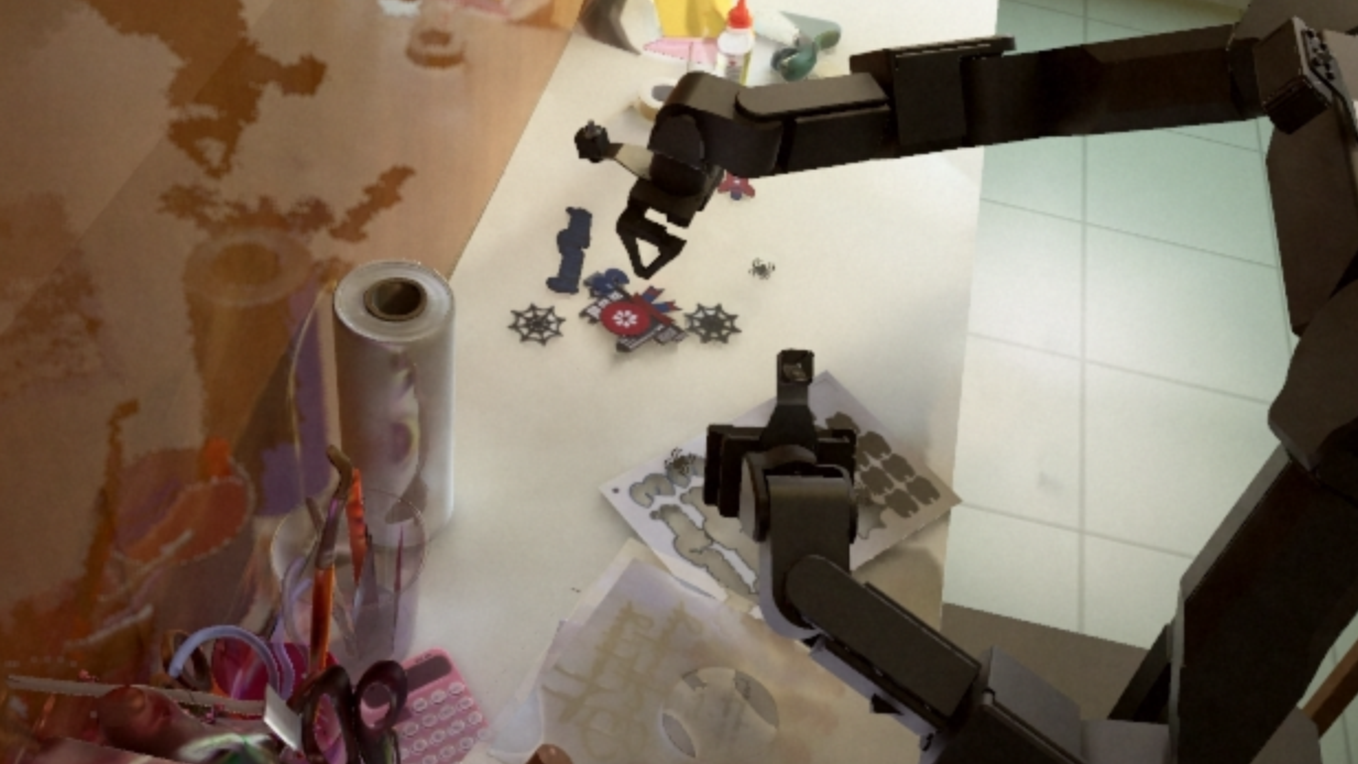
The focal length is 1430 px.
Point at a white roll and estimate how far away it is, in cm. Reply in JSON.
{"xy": [399, 324], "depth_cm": 112.1}
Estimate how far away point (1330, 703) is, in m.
1.947
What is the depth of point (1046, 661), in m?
1.910
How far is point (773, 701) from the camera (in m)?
1.096
